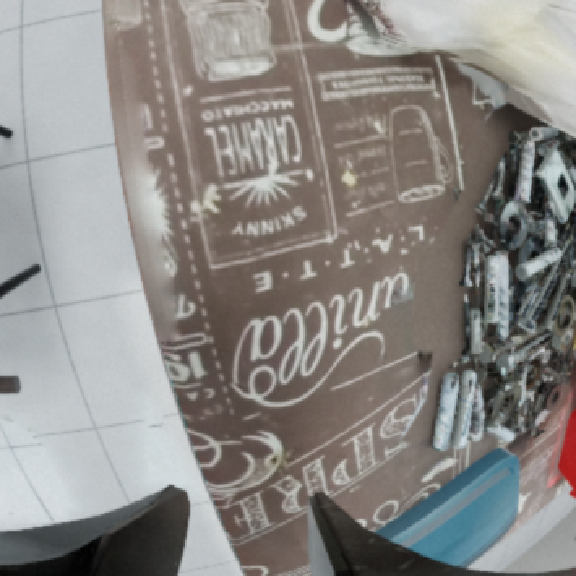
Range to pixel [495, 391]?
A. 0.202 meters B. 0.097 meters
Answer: A.
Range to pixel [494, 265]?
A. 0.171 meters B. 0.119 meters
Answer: A.
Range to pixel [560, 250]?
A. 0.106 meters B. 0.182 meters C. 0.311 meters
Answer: B.
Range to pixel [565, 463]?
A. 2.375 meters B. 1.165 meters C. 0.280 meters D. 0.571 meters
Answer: C.
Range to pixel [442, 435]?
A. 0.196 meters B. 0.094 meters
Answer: A.
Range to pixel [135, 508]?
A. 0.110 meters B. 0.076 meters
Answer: B.
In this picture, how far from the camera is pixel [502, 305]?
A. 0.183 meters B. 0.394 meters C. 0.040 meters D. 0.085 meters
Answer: A.
